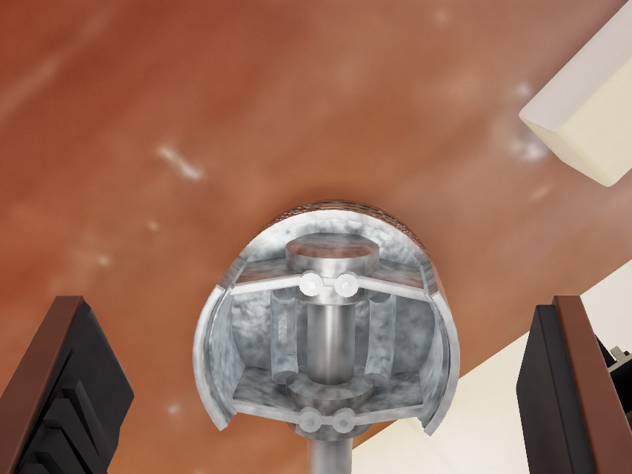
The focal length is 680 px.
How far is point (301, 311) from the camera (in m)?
0.148
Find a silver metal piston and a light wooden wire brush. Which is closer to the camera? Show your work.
Silver metal piston: pixel (364, 309), depth ~ 14.8 cm
Light wooden wire brush: pixel (598, 101), depth ~ 12.2 cm
Comparison: 12.2 < 14.8
Closer: light wooden wire brush
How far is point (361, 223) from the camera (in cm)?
14.3
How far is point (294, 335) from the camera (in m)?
0.146
